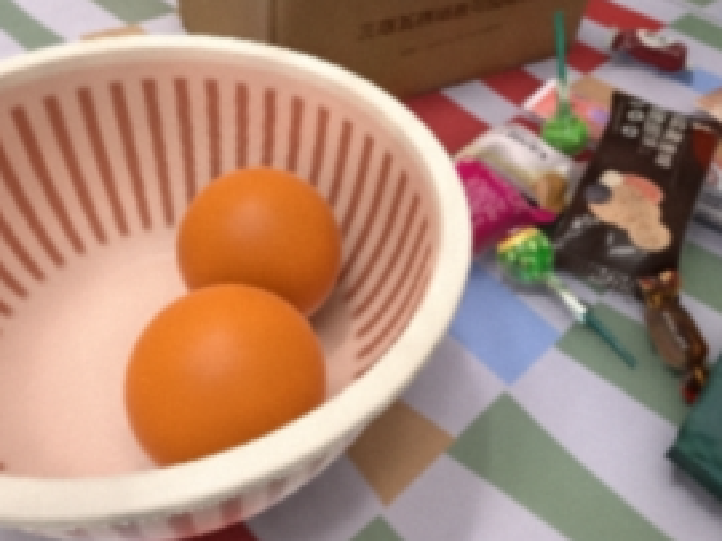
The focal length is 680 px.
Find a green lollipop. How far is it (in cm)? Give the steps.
Position in the image: (528, 245)
Opposite edges: (505, 235), (636, 366)
Apparent span = sqrt((636 - 505)**2 + (366 - 235)**2) = 185 px
Physical span ~ 7.5 cm
Distance from the camera = focal length * physical span / apparent span = 680 * 7.5 / 185 = 27.6 cm
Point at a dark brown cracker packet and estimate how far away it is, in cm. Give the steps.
Position in the image: (627, 199)
Opposite edges: (583, 172), (691, 218)
Apparent span = sqrt((691 - 583)**2 + (218 - 172)**2) = 117 px
Physical span ~ 5.4 cm
Distance from the camera = focal length * physical span / apparent span = 680 * 5.4 / 117 = 31.4 cm
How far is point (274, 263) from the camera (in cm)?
22.8
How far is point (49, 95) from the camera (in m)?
0.25
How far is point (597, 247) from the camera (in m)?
0.31
